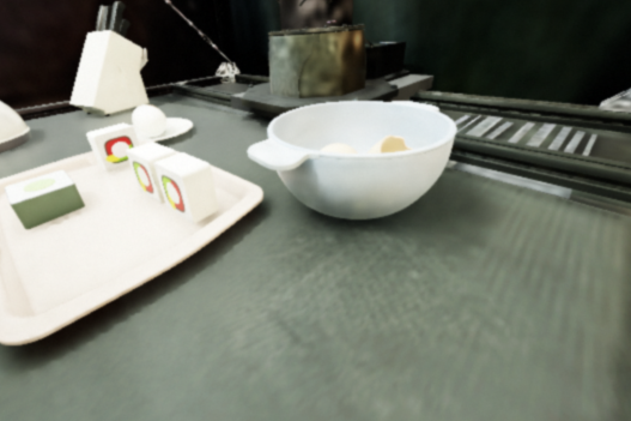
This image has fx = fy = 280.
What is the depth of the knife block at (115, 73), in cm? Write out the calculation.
Physical size ≈ 14.2 cm
Edges: (105, 116), (125, 38)
Apparent size = √((125 - 105)² + (116 - 38)²) = 81 px
Depth = focal length × physical size / apparent size = 280 × 14.2 / 81 = 49.1 cm
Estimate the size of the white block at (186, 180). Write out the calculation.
Physical size ≈ 5.1 cm
Edges: (178, 153), (199, 221)
Apparent size = √((199 - 178)² + (221 - 153)²) = 71 px
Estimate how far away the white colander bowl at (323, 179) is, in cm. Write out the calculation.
Physical size ≈ 10.7 cm
Edges: (252, 160), (447, 160)
Apparent size = 447 - 252 = 195 px
Depth = focal length × physical size / apparent size = 280 × 10.7 / 195 = 15.4 cm
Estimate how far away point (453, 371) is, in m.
0.099
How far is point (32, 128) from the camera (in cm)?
44.9
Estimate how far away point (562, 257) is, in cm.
14.2
